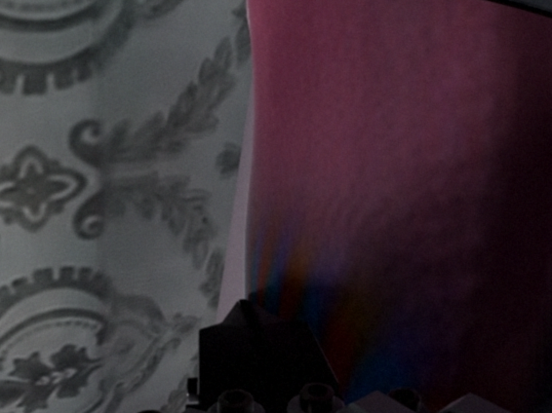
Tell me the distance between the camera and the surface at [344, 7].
about 78 mm
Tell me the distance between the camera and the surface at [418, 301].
about 75 mm
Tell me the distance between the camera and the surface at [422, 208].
about 73 mm
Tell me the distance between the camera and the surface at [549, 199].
about 63 mm
